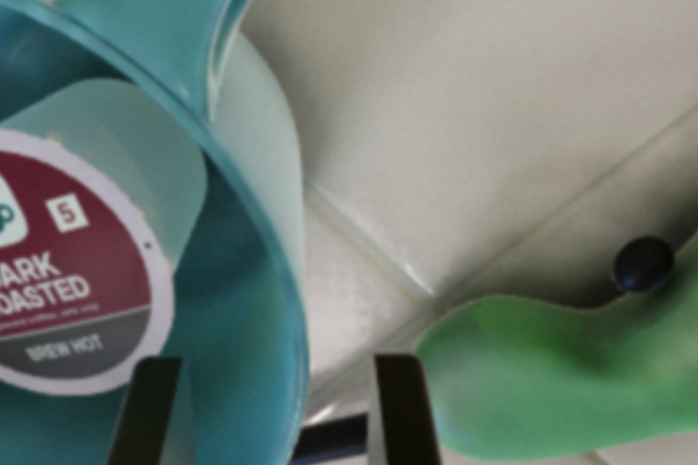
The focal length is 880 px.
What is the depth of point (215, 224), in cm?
17.8
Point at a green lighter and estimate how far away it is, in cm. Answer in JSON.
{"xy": [503, 375], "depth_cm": 16.8}
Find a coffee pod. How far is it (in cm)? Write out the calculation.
Position in the image: (12, 261)
Edges: (11, 116), (110, 390)
Size in pixels = √((110 - 11)² + (390 - 116)²) = 291 px
Actual size ≈ 4.7 cm
Distance = focal length · actual size / size in pixels = 880 · 4.7 / 291 = 14.2 cm
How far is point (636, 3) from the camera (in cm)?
14.4
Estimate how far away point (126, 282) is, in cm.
13.7
